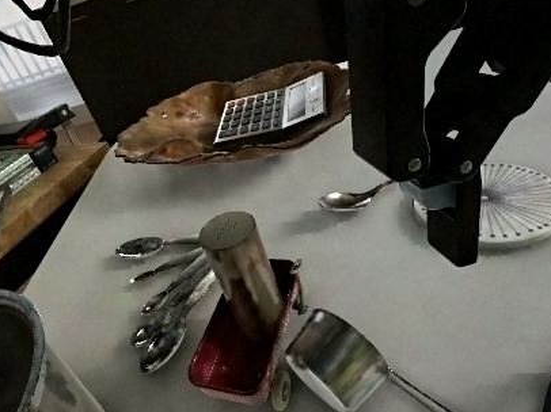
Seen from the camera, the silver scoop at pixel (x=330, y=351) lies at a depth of 21.1 cm.
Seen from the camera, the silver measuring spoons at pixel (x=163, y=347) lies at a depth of 29.4 cm.
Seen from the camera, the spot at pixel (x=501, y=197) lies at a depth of 33.2 cm.
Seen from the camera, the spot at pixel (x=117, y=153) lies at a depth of 49.1 cm.
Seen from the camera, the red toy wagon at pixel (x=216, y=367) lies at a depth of 24.4 cm.
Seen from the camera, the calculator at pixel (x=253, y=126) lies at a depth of 48.6 cm.
